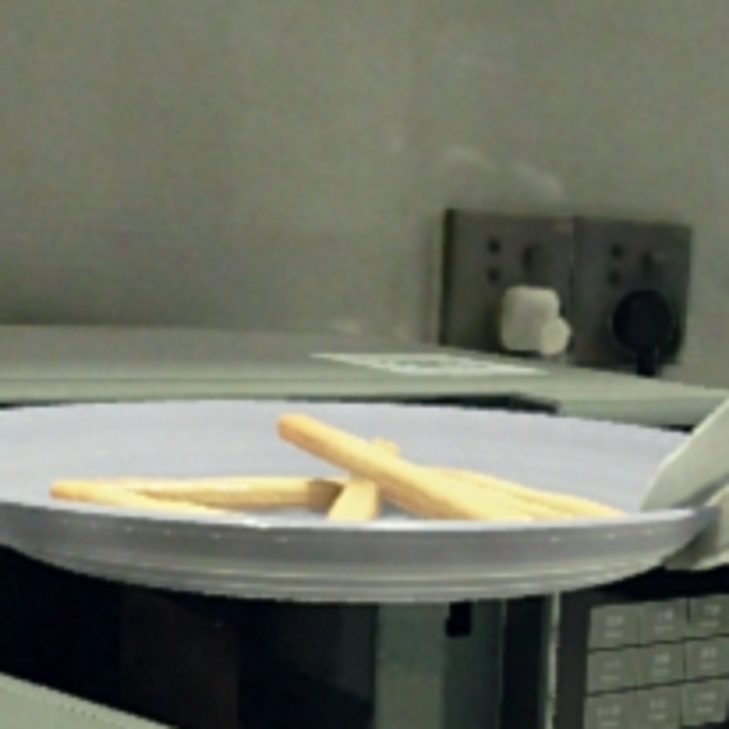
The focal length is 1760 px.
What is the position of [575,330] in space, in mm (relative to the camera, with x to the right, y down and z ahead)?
(126, -20, 1054)

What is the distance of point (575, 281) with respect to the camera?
1050 millimetres

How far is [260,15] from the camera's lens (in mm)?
940

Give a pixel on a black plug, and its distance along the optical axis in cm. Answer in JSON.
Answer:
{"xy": [642, 320], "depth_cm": 105.7}

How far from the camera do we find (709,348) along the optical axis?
1121 mm

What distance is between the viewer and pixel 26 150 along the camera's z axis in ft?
2.898

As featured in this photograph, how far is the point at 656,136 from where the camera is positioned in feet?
3.552

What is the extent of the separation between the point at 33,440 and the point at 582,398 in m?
0.224

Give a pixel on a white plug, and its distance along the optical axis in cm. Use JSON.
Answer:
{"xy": [521, 320], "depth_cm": 100.5}

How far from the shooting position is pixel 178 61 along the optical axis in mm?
920

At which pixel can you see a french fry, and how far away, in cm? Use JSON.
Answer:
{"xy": [327, 440], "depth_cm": 40.2}

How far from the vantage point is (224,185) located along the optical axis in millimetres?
938

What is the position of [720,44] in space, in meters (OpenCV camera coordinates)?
(0.223, -0.200, 1.102)

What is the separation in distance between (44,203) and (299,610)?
0.326 metres

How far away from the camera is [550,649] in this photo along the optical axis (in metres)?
0.588
